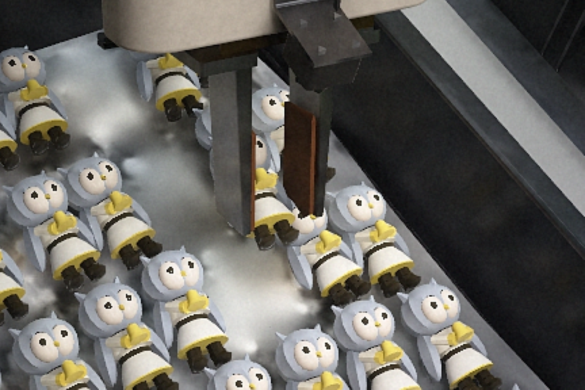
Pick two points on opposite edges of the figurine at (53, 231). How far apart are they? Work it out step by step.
Physical span ≈ 5.9 cm
Opposite edges: (27, 177), (81, 288)
Apparent span = √((81 - 27)² + (288 - 177)²) = 123 px
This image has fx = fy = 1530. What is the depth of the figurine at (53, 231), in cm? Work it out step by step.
Depth = focal length × physical span / apparent span = 1530 × 5.9 / 123 = 73.4 cm
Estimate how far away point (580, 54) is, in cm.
98.7
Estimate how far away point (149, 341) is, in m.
0.68
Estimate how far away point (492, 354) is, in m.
0.73
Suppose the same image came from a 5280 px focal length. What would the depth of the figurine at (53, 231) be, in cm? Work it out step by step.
Depth = focal length × physical span / apparent span = 5280 × 5.9 / 123 = 253.3 cm
